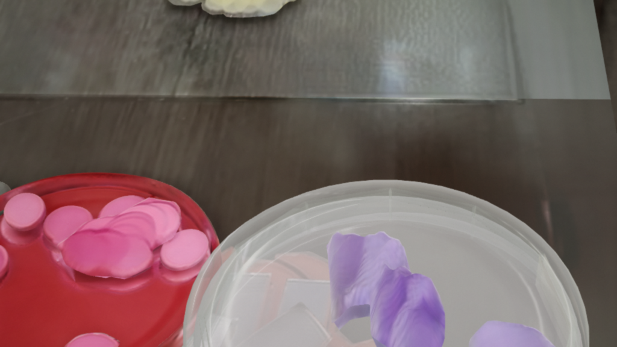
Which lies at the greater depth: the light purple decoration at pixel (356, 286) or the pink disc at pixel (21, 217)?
That would be the pink disc.

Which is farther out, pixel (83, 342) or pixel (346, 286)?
Pixel (83, 342) lies farther out.

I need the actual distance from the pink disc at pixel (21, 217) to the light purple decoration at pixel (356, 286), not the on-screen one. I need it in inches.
Roughly 7.3 inches in a straight line.

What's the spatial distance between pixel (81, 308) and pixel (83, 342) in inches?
Straight line: 0.8 inches.

